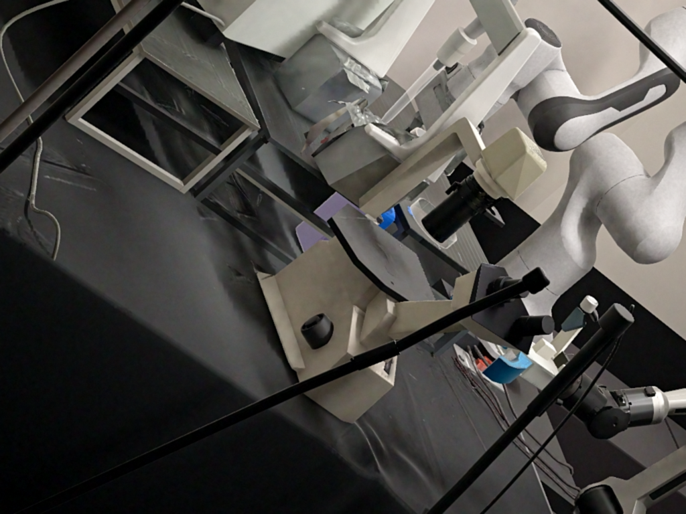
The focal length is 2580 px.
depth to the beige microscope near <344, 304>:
3.6 metres.
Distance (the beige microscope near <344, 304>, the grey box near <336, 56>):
0.5 metres.
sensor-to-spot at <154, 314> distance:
3.4 metres.
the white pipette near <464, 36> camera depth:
3.8 metres.
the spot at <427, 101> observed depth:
4.2 metres.
